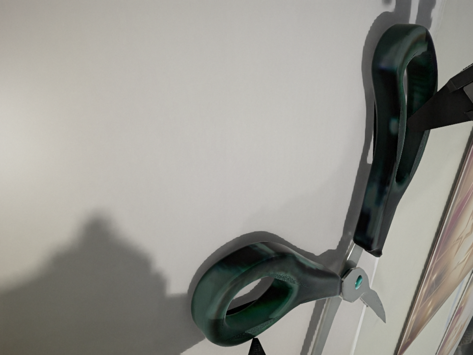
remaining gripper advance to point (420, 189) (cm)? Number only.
12.8
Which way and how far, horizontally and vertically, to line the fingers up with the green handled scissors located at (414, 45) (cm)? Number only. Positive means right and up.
(6.0, 11.4)
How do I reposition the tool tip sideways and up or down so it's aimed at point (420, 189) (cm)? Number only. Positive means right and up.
(13.2, 1.9)
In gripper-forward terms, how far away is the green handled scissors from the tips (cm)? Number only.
2.2
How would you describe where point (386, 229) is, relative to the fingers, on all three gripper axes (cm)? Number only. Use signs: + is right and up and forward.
(7.1, 2.5, 4.7)
